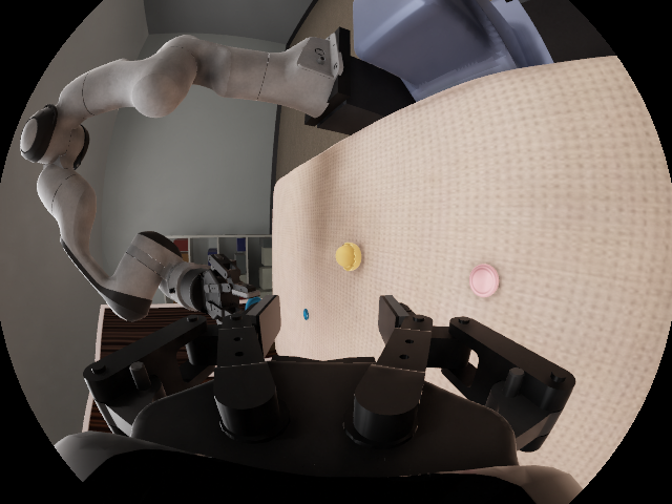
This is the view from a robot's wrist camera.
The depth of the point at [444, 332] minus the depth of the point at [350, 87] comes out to -29.9 cm.
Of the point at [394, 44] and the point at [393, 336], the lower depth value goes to the point at [393, 336].
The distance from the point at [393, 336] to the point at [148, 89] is 44.4 cm.
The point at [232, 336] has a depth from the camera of 6.3 cm.
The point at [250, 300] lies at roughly 27.9 cm from the camera.
